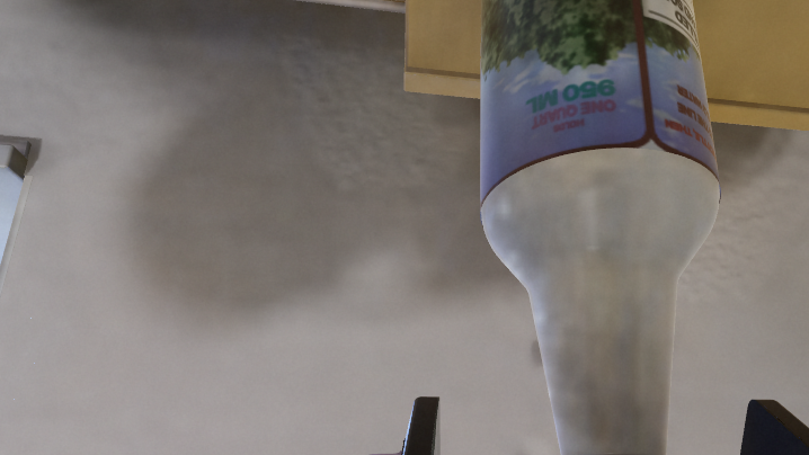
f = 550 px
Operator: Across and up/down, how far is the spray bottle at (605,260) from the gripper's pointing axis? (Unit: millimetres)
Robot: right: 7 millimetres, up: 43 millimetres
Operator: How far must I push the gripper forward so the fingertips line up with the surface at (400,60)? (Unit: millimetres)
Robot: about 340 millimetres
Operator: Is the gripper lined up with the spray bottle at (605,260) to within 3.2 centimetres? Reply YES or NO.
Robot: NO
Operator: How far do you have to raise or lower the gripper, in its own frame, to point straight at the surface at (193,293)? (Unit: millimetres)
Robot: down: 15 millimetres
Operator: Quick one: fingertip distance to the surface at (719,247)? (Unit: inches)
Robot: about 13.4 inches
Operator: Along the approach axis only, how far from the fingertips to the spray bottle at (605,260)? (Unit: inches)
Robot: about 0.5 inches
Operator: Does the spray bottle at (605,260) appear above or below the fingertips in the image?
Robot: above
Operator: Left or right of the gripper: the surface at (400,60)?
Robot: left
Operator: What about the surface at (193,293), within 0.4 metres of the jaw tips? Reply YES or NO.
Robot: YES
